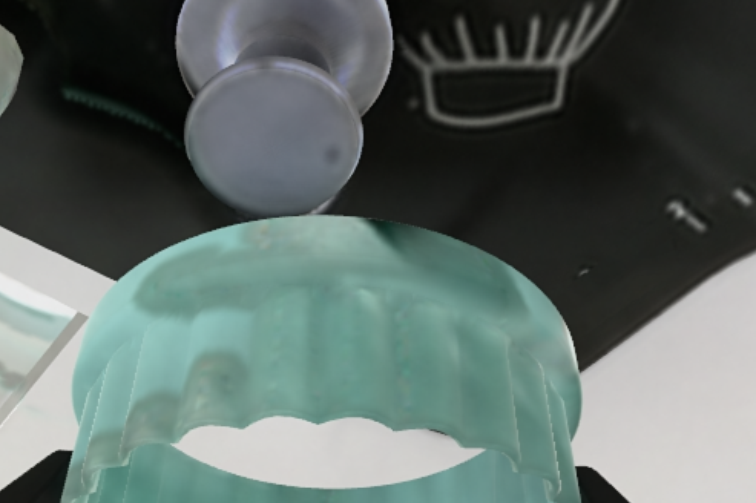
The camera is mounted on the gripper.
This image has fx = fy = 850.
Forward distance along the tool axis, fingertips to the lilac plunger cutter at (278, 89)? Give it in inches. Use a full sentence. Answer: The axial distance from the jaws to the lilac plunger cutter at (278, 89) is 0.8 in.
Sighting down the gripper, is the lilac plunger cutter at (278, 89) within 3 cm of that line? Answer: No.
